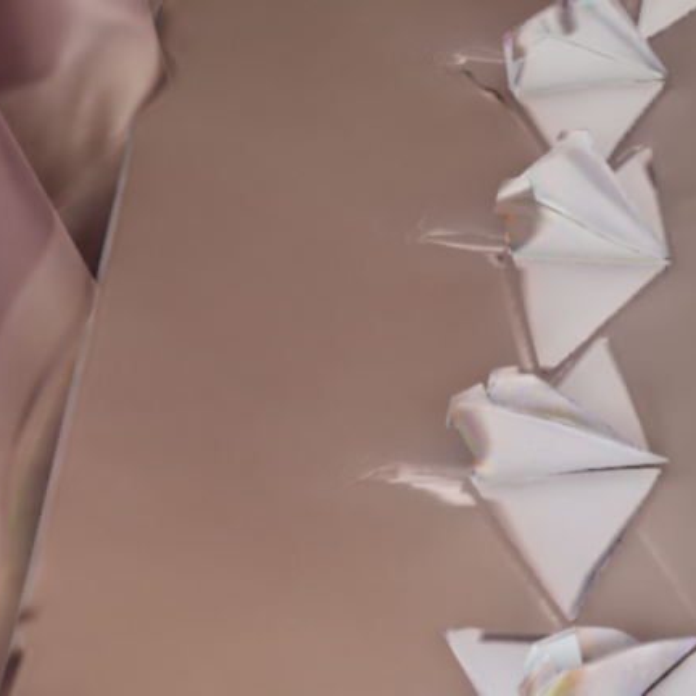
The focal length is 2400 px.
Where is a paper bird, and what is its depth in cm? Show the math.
Position in the image: (582, 231)
Edges: (558, 135), (612, 315)
Size in the image = √((612 − 558)² + (315 − 135)²) = 188 px
Physical size ≈ 6.9 cm
Depth = focal length × physical size ÷ size in the image = 2400 × 6.9 ÷ 188 = 88.1 cm
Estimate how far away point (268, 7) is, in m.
1.138
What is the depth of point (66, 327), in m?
0.968
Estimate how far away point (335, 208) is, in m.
0.988
